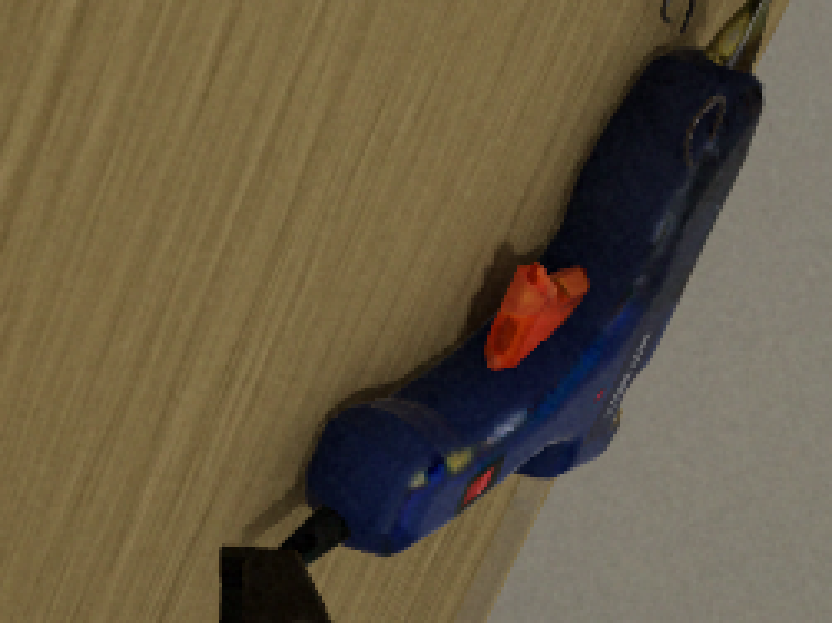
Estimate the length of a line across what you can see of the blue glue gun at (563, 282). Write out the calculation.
Real size ≈ 15.8 cm
Edge pixels: (389, 556), (745, 0)
Size in pixels = √((745 − 389)² + (556 − 0)²) = 660 px
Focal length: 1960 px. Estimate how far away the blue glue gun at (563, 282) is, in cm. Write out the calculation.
Depth = focal length × real size ÷ size in pixels = 1960 × 15.8 ÷ 660 = 46.9 cm
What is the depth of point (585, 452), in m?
0.498
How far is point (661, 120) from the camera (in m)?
0.470
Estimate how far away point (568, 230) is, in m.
0.485
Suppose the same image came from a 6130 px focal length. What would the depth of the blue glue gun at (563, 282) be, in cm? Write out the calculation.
Depth = focal length × real size ÷ size in pixels = 6130 × 15.8 ÷ 660 = 146.7 cm
